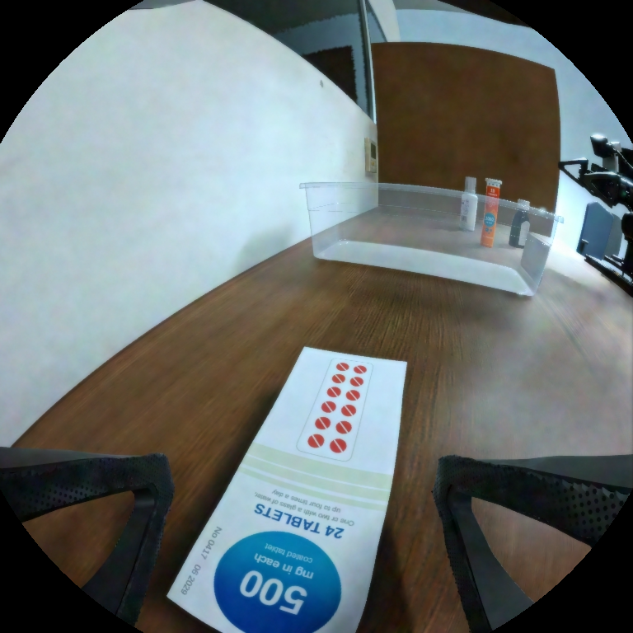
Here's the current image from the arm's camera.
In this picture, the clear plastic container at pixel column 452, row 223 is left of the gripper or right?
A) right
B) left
A)
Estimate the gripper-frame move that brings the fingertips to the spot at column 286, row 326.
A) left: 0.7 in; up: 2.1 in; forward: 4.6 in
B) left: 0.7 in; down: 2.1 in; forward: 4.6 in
A)
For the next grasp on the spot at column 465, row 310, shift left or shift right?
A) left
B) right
B)
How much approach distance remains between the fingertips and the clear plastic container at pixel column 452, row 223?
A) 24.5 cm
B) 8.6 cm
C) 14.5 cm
C)
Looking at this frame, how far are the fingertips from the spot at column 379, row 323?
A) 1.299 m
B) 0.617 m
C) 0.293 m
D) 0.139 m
D)
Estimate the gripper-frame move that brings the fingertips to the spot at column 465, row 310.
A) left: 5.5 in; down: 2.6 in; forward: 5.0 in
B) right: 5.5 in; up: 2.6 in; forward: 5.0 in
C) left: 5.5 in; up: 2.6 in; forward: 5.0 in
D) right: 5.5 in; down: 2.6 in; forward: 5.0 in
B)
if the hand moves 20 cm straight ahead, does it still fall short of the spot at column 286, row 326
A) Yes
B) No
B)
